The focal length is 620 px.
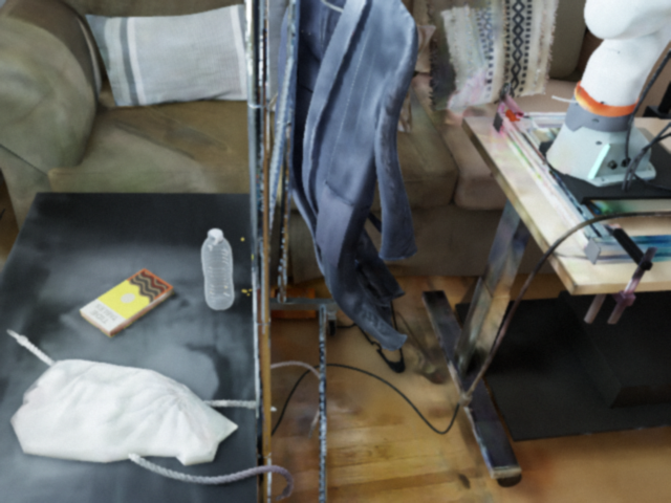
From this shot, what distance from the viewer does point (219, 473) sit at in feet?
3.43

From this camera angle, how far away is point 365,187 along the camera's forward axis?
52.83 inches

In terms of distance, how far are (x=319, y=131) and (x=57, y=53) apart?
0.86 meters

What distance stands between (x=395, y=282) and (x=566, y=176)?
57.7 cm

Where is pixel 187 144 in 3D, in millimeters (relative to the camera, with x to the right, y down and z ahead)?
(-442, -320, 1838)

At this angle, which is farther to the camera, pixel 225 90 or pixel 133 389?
pixel 225 90

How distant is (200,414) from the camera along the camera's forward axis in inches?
43.79

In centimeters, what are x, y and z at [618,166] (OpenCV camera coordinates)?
(57.5, -17.4, 125.6)

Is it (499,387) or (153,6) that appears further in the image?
(153,6)

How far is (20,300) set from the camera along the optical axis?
4.303ft

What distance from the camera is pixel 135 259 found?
1441 mm

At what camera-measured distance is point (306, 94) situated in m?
1.62

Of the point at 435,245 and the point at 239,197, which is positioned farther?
the point at 435,245

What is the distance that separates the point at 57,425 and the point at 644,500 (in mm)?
1408

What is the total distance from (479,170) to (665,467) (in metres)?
0.97

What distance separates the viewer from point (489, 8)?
82.11 inches

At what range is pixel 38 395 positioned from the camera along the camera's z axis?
43.70 inches
